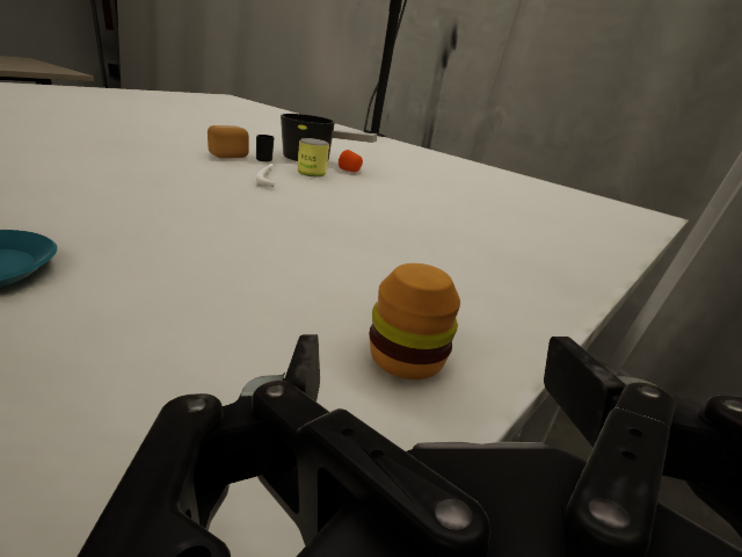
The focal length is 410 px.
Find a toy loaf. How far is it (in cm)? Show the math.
Location: (233, 146)
Endpoints: (228, 125), (228, 157)
Apparent span = 157 - 125 = 32 px
Actual span ≈ 5.0 cm
Depth = focal length * actual span / apparent span = 410 * 5.0 / 32 = 64.1 cm
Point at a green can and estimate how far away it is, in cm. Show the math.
Location: (318, 166)
Endpoints: (311, 176), (314, 139)
Apparent span = sqrt((314 - 311)^2 + (176 - 139)^2) = 37 px
Actual span ≈ 5.6 cm
Depth = focal length * actual span / apparent span = 410 * 5.6 / 37 = 62.1 cm
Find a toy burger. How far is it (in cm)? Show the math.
Location: (423, 303)
Endpoints: (400, 377), (428, 264)
Apparent span = sqrt((428 - 400)^2 + (377 - 264)^2) = 116 px
Actual span ≈ 6.9 cm
Depth = focal length * actual span / apparent span = 410 * 6.9 / 116 = 24.4 cm
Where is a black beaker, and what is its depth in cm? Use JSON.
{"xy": [264, 156], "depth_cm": 68.8}
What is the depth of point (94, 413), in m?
0.20
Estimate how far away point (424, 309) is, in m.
0.23
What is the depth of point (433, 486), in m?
0.07
